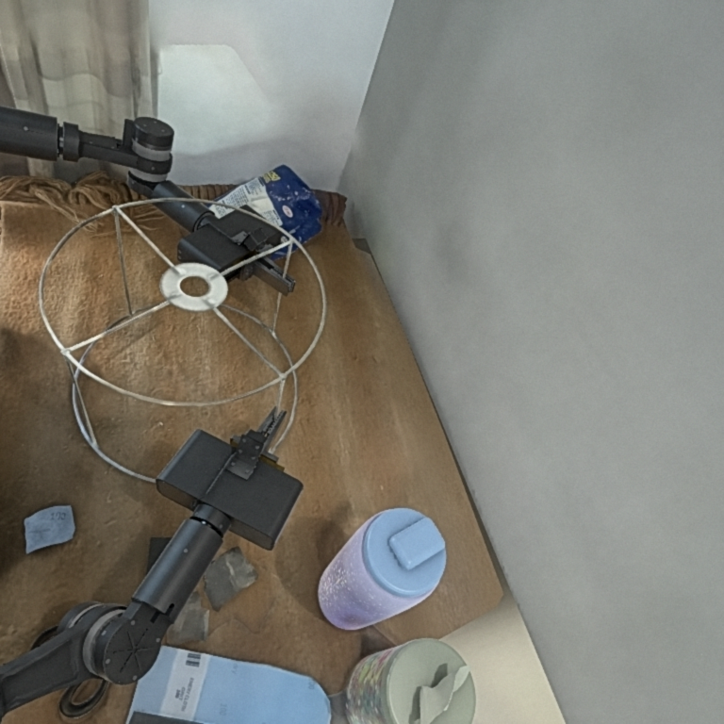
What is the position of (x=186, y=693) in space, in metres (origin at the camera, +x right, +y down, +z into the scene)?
(-0.196, 0.369, 0.577)

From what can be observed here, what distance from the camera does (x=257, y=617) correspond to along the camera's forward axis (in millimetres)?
643

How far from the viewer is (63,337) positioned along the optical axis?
2.548ft

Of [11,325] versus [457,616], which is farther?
[11,325]

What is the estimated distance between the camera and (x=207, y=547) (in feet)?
1.743

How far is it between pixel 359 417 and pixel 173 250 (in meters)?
0.452

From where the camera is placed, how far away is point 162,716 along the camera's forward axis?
559 millimetres

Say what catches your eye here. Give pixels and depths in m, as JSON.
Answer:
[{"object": "lilac glitter tumbler", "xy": [346, 609], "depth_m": 0.572}, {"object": "worn grey sandpaper scrap", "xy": [230, 579], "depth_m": 0.655}, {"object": "black-handled scissors", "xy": [68, 696], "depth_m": 0.544}, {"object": "floral patterned container", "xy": [360, 701], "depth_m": 0.565}]

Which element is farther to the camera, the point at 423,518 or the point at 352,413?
the point at 352,413

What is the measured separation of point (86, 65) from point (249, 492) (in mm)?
777

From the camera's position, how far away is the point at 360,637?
0.664 meters

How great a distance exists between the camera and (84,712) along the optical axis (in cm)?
54.1

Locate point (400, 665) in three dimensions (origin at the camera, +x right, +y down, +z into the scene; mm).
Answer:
(38, 301, 514)

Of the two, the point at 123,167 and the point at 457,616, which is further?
the point at 123,167

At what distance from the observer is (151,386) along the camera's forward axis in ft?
2.539

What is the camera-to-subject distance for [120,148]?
75.3 centimetres

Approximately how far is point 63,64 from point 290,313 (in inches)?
21.25

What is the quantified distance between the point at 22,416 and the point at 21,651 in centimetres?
29.0
